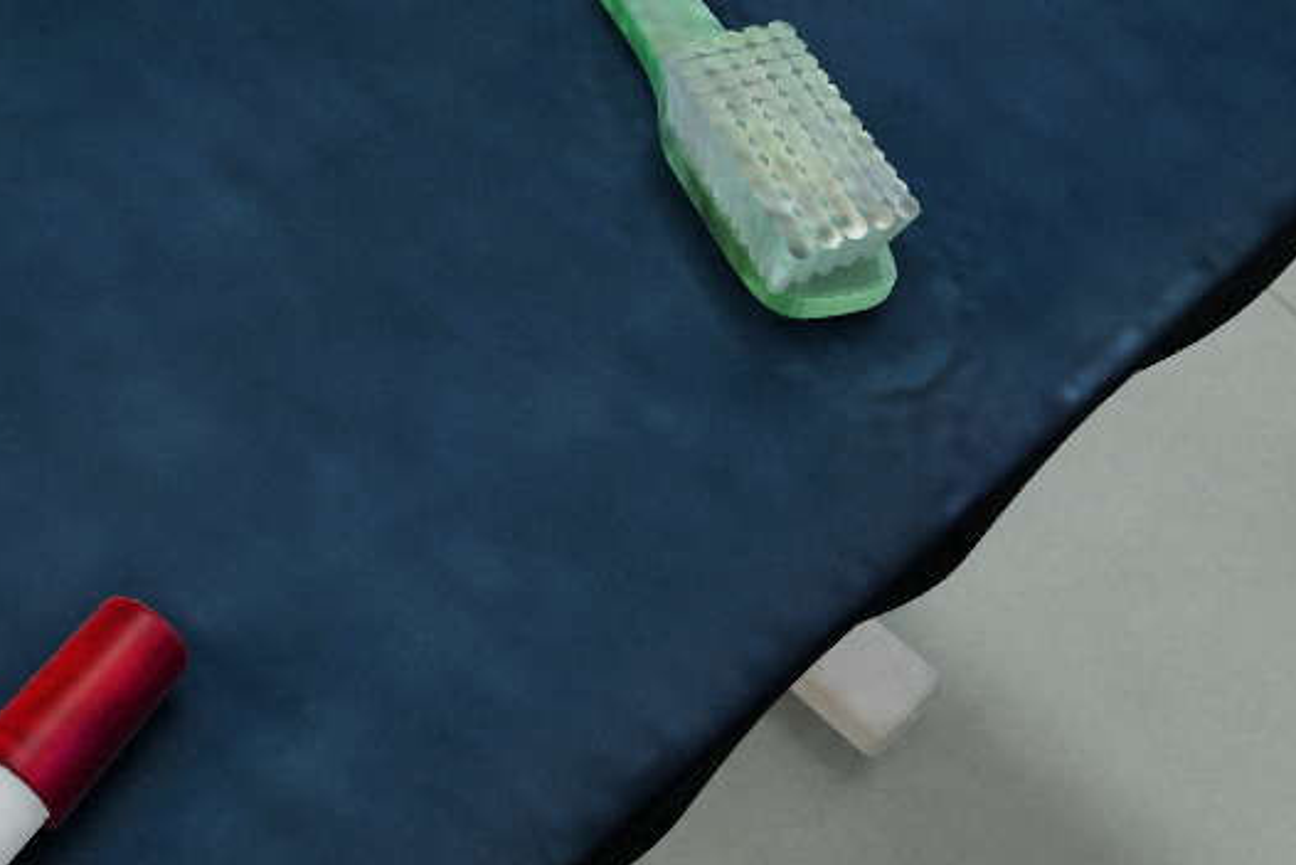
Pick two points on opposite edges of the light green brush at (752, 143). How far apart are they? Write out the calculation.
Real size ≈ 3.8 cm
Edge pixels: (685, 190), (835, 86)
Size in pixels = √((835 − 685)² + (190 − 86)²) = 183 px
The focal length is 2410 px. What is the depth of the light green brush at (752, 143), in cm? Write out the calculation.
Depth = focal length × real size / size in pixels = 2410 × 3.8 / 183 = 50.0 cm
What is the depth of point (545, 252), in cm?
50.2
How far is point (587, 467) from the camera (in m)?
0.479
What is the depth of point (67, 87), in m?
0.505
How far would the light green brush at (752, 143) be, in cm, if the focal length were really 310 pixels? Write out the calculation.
Depth = focal length × real size / size in pixels = 310 × 3.8 / 183 = 6.4 cm
